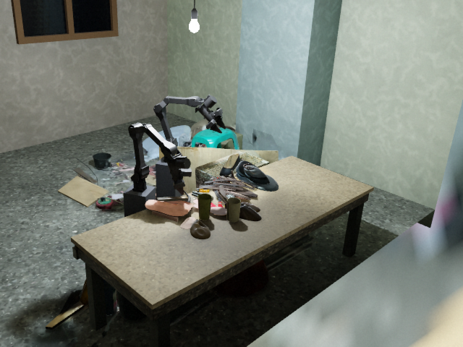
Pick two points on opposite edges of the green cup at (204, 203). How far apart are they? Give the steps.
True size ≈ 14.0 cm
Edge pixels: (204, 193), (204, 220)
Size in the image = 220 - 193 = 27 px
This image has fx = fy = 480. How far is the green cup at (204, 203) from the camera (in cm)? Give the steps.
Depth = focal length · true size / size in the image = 480 · 14.0 / 27 = 248.9 cm
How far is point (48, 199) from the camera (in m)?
3.844
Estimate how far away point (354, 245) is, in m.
3.144
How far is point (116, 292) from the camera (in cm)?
259.1
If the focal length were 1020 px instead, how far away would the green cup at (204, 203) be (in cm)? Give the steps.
Depth = focal length · true size / size in the image = 1020 · 14.0 / 27 = 528.9 cm
